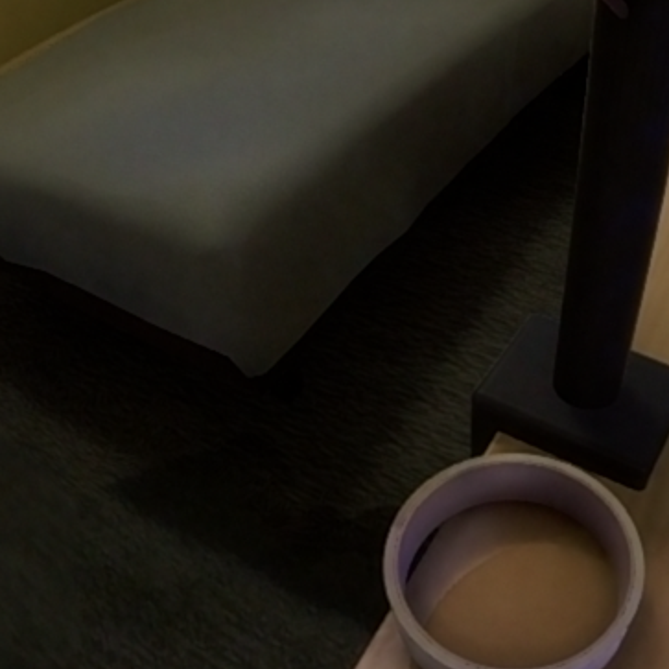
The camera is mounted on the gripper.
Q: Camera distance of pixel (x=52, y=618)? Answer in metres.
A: 1.127 metres.
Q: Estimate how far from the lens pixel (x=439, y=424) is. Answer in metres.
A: 1.301 metres.
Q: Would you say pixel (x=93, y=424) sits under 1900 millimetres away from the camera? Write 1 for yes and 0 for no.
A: 1
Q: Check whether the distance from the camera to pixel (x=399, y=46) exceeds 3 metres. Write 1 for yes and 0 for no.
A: 0
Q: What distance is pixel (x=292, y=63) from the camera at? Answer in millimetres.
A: 1285 millimetres.
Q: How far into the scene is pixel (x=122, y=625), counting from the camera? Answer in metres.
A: 1.101 metres.
